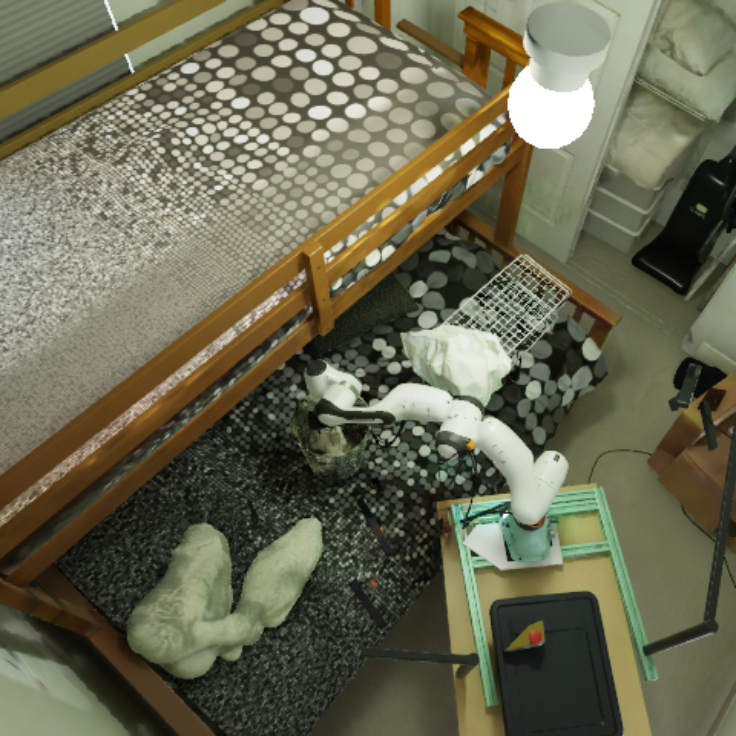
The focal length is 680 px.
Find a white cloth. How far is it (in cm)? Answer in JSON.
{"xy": [474, 353], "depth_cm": 230.6}
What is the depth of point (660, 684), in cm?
297.3
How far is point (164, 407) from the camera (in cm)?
163.9
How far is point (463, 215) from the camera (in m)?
2.98
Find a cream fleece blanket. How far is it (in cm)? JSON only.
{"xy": [163, 630], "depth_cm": 199.1}
